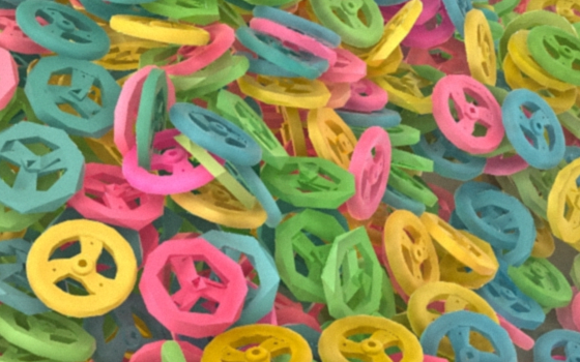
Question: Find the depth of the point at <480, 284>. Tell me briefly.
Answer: About 65.7 centimetres.

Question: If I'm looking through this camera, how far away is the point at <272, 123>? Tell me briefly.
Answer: The depth is 64.9 centimetres.

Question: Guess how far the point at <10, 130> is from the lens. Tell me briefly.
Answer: Roughly 57.1 centimetres.

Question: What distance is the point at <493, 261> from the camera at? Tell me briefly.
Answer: Close to 66.6 centimetres.

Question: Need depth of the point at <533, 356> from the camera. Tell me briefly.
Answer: About 65.5 centimetres.

